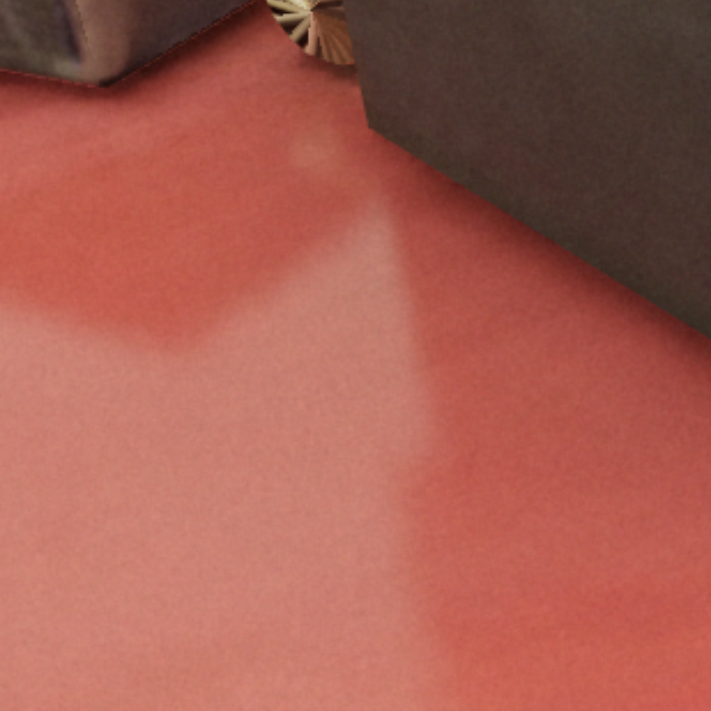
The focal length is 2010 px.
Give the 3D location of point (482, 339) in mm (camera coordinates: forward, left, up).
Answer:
(311, -20, 3)

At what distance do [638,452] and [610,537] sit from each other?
1.9cm

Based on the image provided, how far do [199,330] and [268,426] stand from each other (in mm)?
35

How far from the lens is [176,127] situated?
40.3 centimetres

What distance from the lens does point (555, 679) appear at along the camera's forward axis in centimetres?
24.1

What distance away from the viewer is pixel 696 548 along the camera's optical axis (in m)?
0.257

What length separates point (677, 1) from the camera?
0.879 ft

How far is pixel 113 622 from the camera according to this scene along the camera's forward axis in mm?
267

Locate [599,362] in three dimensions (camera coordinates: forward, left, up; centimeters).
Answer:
(29.9, -3.6, -0.1)

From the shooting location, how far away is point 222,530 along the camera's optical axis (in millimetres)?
281

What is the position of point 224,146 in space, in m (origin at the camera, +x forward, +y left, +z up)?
(0.391, 0.026, 0.041)

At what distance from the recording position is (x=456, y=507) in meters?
0.275

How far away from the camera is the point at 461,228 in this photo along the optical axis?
34.3 cm

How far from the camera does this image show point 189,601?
268 mm
